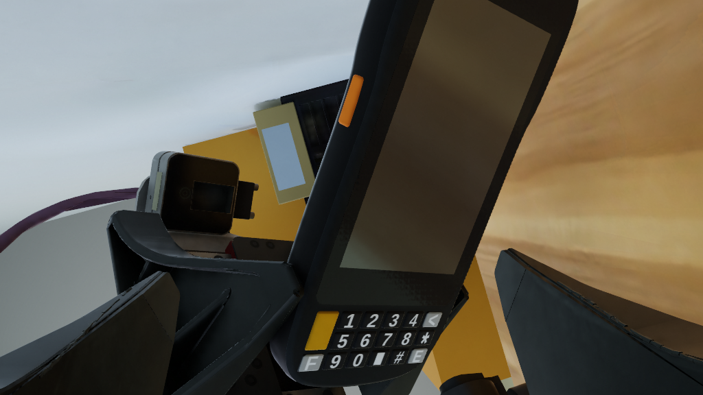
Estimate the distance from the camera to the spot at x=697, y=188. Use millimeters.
315 mm.
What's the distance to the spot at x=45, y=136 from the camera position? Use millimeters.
1183 mm.
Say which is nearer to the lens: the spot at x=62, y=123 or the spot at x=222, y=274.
The spot at x=222, y=274.
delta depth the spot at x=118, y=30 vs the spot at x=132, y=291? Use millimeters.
610 mm.
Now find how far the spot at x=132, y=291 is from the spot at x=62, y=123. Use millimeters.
1133 mm.
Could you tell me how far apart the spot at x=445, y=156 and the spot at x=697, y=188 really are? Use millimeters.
213 mm.
